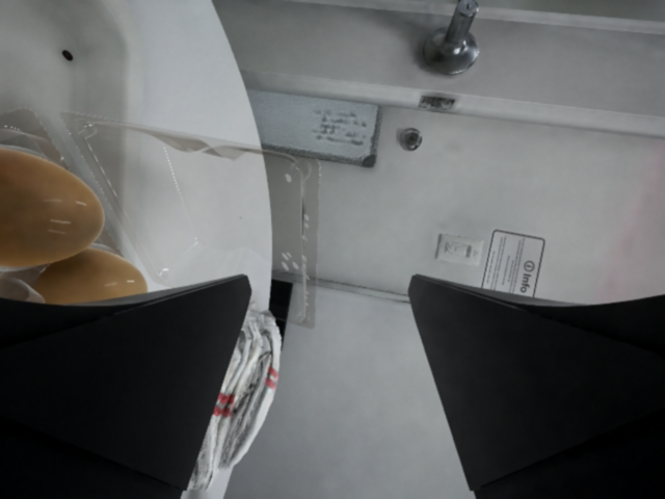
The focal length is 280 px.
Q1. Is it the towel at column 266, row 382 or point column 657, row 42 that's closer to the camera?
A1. towel at column 266, row 382

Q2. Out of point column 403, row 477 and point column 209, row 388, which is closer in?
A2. point column 209, row 388

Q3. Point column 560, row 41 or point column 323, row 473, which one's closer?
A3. point column 560, row 41

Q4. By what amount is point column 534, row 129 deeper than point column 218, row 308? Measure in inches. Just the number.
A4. 25.6

